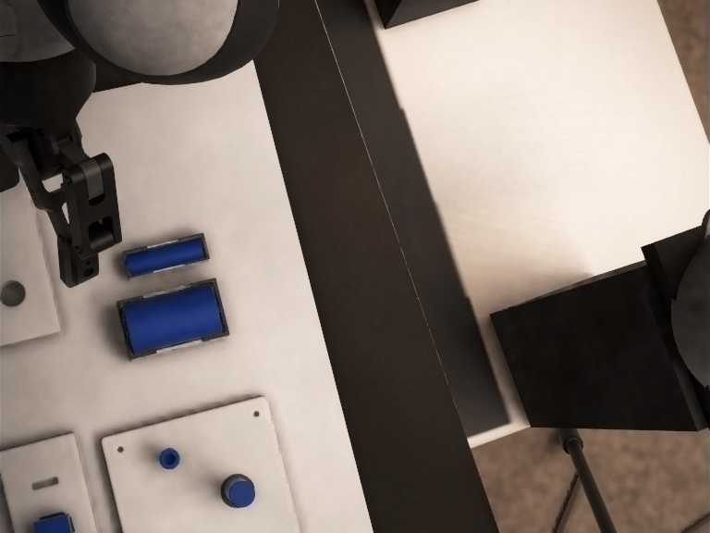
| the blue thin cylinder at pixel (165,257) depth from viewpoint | 81 centimetres |
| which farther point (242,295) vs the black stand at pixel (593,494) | the black stand at pixel (593,494) |
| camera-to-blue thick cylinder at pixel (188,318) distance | 79 centimetres |
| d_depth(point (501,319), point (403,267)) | 56 centimetres |
